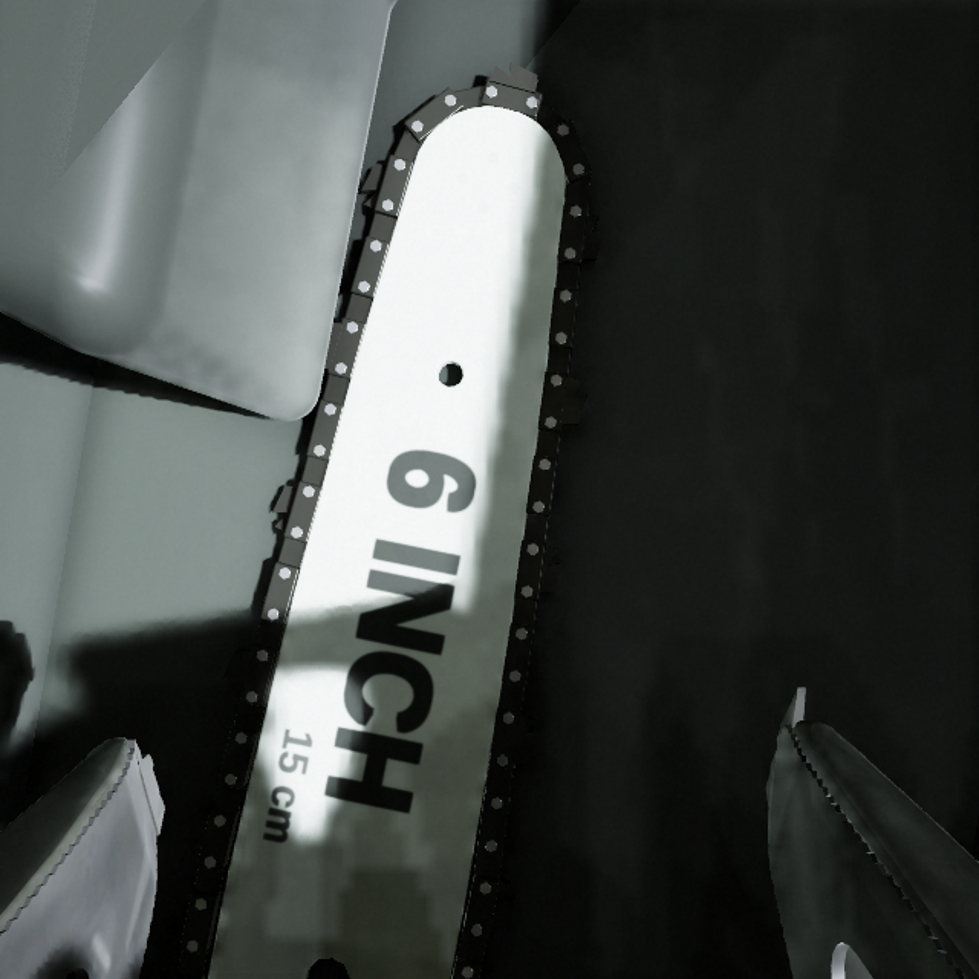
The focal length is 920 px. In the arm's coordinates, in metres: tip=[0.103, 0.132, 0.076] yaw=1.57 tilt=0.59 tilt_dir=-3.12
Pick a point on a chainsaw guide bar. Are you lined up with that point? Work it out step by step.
Chainsaw guide bar: pixel (398, 563)
Spot straight below the gripper: (478, 676)
Gap right in the picture ≈ -0.012 m
Gap up in the picture ≈ 0.017 m
Picture right, in the arm's axes = (cos(yaw), sin(yaw)) = (cos(1.57), sin(1.57)) = (0.001, 1.000)
Picture up, in the arm's axes = (-sin(yaw), cos(yaw)) = (-1.000, 0.001)
Move = gap right · picture right + gap up · picture up = -0.012 · (0.001, 1.000) + 0.017 · (-1.000, 0.001) = (-0.017, -0.012) m
Goal = tip + move = (0.103, 0.132) + (-0.017, -0.012) = (0.086, 0.120) m
Distance to move = √((-0.017)² + (-0.012)²) = 0.021 m
Lined up (within 0.02 m)? 0.021 ≥ 0.02, so no
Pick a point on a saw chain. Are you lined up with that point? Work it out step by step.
Saw chain: pixel (248, 689)
Spot straight below the gripper: (478, 676)
Gap right in the picture ≈ -0.035 m
Gap up in the picture ≈ -0.002 m
Picture right, in the arm's axes = (cos(yaw), sin(yaw)) = (cos(1.57), sin(1.57)) = (0.001, 1.000)
Picture up, in the arm's axes = (-sin(yaw), cos(yaw)) = (-1.000, 0.001)
Move = gap right · picture right + gap up · picture up = -0.035 · (0.001, 1.000) + (-0.002) · (-1.000, 0.001) = (0.002, -0.035) m
Goal = tip + move = (0.103, 0.132) + (0.002, -0.035) = (0.105, 0.097) m
Distance to move = √(0.002² + (-0.035)²) = 0.035 m
Lined up (within 0.02 m)? 0.035 ≥ 0.02, so no
